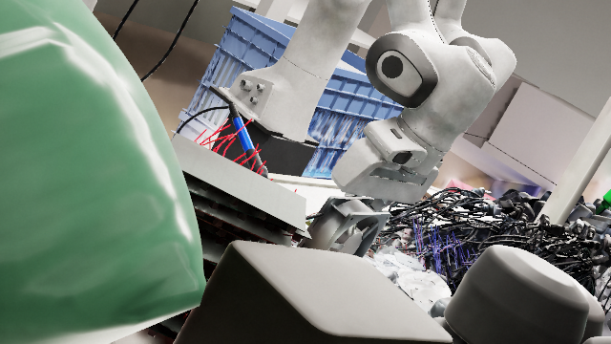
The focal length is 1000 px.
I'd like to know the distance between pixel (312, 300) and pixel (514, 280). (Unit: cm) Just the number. 25.8
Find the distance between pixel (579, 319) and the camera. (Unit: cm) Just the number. 103.2
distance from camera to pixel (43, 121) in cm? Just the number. 64.1
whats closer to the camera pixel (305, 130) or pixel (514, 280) pixel (514, 280)
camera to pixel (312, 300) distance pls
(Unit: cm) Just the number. 86.1
